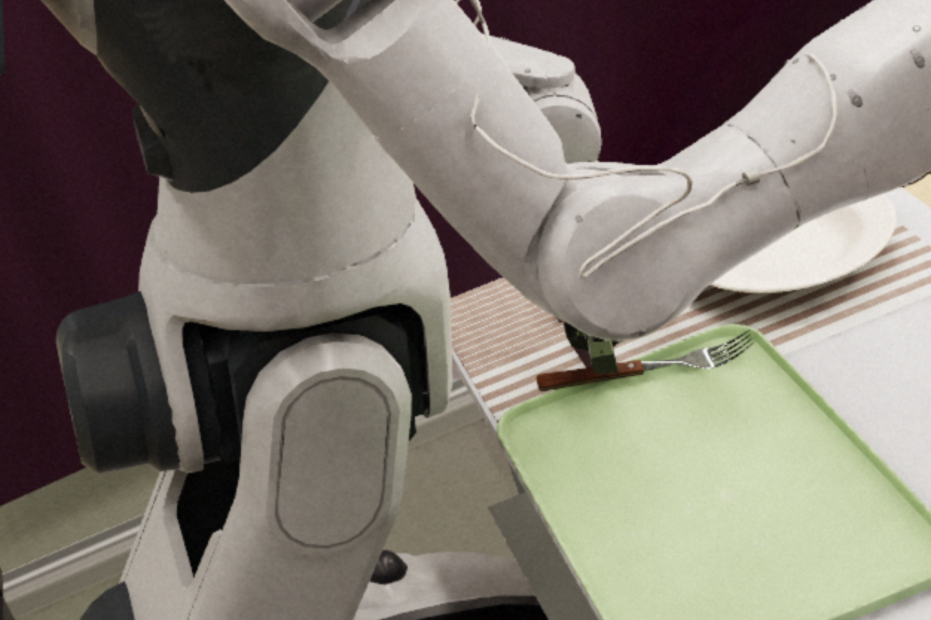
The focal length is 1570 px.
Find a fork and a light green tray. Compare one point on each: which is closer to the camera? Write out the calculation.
Fork: pixel (561, 379), depth ≈ 148.1 cm
Light green tray: pixel (799, 504), depth ≈ 127.0 cm
Compare the depths: 127.0 < 148.1
Closer to the camera: light green tray
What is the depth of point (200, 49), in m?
1.111
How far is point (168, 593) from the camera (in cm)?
138.9
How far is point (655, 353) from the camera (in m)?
1.489
